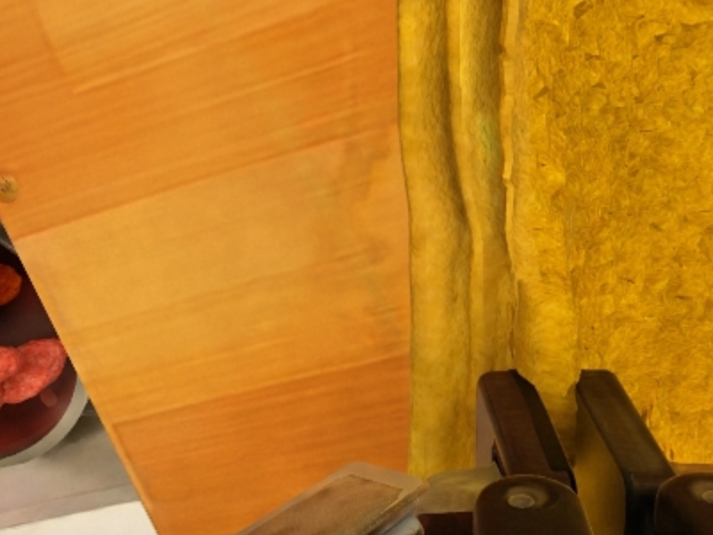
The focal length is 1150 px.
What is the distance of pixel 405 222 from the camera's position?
28.6cm

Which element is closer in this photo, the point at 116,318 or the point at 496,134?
the point at 496,134

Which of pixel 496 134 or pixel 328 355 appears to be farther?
pixel 328 355

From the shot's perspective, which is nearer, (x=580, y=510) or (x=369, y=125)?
(x=580, y=510)

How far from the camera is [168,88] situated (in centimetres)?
28.4

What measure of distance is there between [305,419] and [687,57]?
158mm

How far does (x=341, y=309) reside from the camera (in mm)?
299

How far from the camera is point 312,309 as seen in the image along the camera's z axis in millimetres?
301

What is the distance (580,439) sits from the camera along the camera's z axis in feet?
0.520

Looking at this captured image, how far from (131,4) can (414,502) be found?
0.624ft

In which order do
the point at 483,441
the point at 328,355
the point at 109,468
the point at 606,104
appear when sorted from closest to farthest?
1. the point at 483,441
2. the point at 606,104
3. the point at 328,355
4. the point at 109,468

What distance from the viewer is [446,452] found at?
0.609 feet

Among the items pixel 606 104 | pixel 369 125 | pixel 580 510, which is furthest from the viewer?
pixel 369 125

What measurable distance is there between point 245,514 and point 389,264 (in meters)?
0.092

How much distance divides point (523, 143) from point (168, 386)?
0.580ft

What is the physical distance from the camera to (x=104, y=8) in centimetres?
27.9

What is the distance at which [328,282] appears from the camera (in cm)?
29.7

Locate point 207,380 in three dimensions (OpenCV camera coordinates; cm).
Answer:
(-4.1, 3.1, 31.6)

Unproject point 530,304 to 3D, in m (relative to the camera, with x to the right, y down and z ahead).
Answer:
(0.025, 0.005, 0.163)

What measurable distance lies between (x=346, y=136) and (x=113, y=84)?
6.0cm

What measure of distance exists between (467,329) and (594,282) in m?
0.037

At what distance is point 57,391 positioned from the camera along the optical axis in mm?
413

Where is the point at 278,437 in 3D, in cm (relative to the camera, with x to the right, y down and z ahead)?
(-2.2, 4.7, 31.9)
